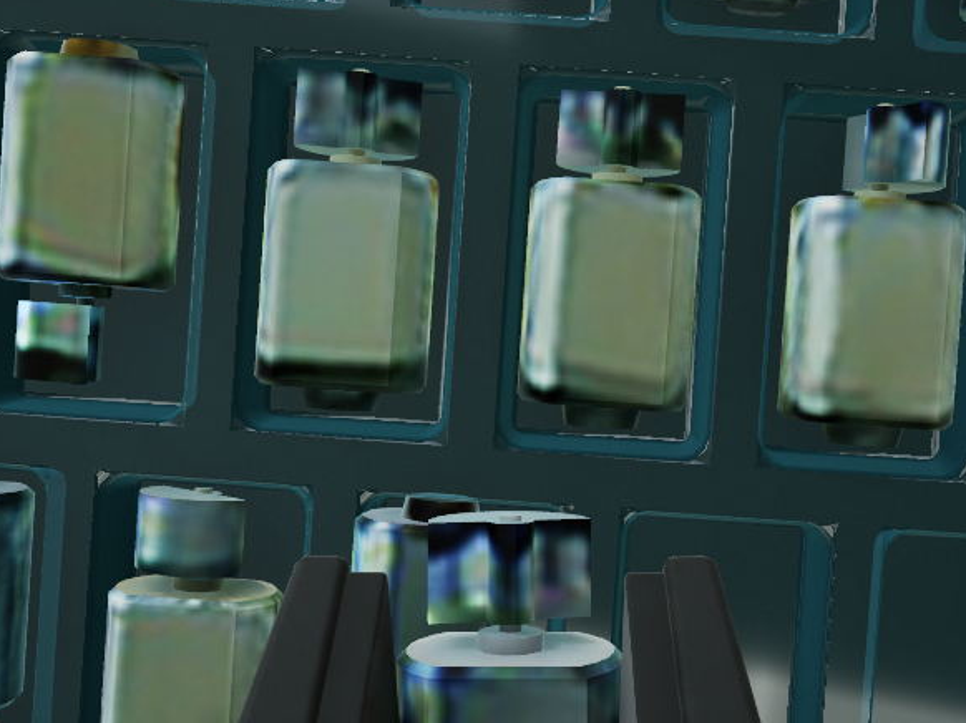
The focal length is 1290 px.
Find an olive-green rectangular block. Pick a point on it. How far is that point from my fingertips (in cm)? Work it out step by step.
Where the fingertips would meet: at (508, 671), depth ≈ 10.7 cm
Olive-green rectangular block: at (67, 209), depth ≈ 14.3 cm
Ahead = object depth - fingertip depth = 14.3 - 10.7 = 3.6 cm
Right of the fingertips ≈ -5.0 cm
Down from the fingertips ≈ -4.3 cm
Straight-line distance = √(ahead² + right² + down²) = √(3.6² + (-5.0)² + (-4.3)²) = 7.5 cm
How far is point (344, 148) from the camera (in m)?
0.150
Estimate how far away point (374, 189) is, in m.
0.143
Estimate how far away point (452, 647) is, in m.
0.113
